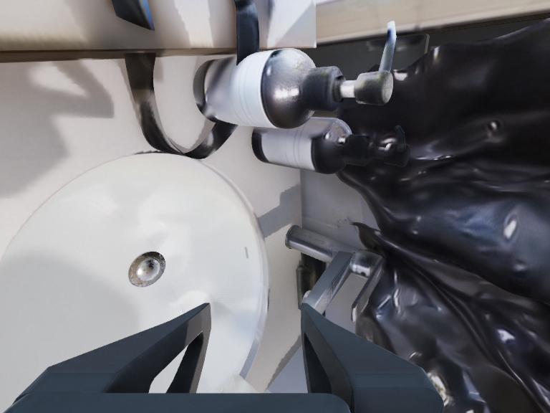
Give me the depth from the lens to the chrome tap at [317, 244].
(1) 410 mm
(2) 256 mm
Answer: (1)
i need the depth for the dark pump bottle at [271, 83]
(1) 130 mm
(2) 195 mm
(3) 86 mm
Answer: (2)
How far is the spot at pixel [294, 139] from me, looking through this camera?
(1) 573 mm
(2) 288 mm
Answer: (2)
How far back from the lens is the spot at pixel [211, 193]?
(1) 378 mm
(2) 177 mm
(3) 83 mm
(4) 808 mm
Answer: (1)
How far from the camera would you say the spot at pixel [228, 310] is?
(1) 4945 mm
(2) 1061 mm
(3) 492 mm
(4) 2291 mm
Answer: (3)
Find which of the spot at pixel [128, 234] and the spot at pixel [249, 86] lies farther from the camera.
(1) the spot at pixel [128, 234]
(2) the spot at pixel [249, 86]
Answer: (1)
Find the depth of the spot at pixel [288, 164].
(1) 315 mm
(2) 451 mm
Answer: (1)
